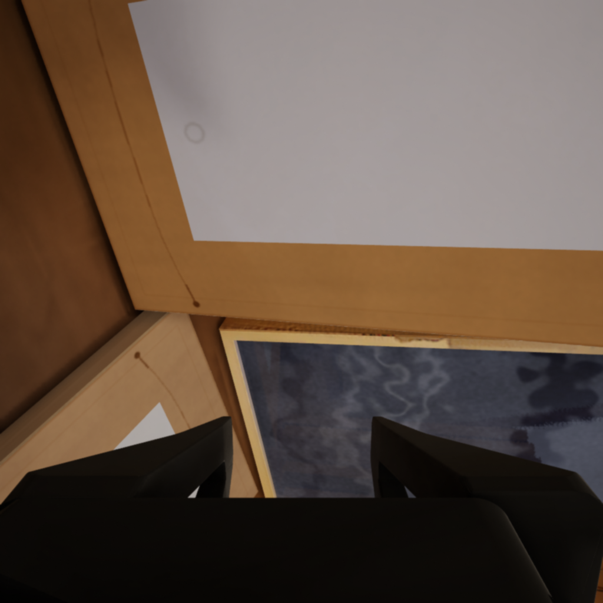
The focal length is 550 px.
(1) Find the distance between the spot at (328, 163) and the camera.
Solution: ~0.242 m.
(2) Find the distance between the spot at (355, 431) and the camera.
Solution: ~0.439 m.
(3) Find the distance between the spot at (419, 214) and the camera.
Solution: ~0.241 m.
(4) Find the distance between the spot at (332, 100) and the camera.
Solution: ~0.227 m.
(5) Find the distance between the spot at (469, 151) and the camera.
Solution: ~0.219 m.
